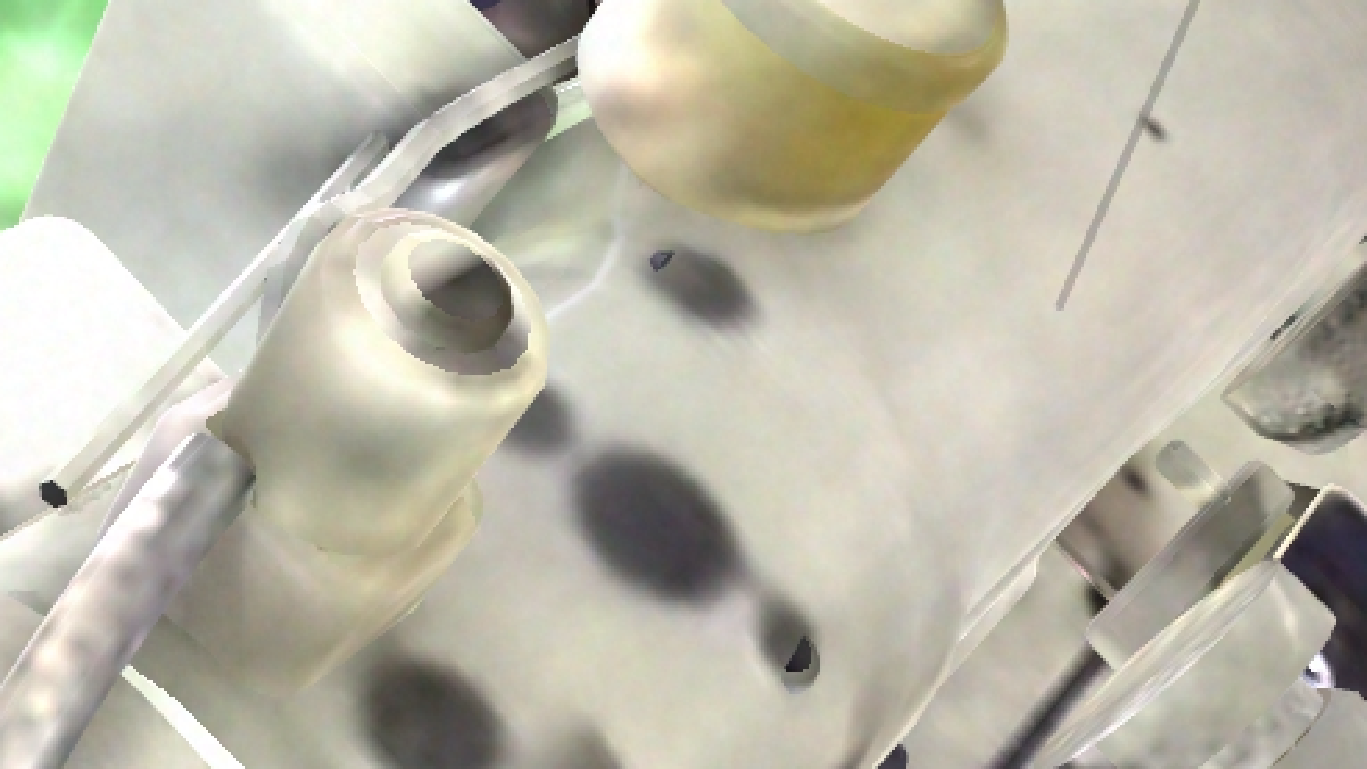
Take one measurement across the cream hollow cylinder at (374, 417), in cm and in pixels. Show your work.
True span: about 3.8 cm
Opposite edges: (183, 628), (513, 264)
Apparent span = sqrt((513 - 183)^2 + (628 - 264)^2) = 491 px
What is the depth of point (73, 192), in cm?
25.4
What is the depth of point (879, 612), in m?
0.198
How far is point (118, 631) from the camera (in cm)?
13.5
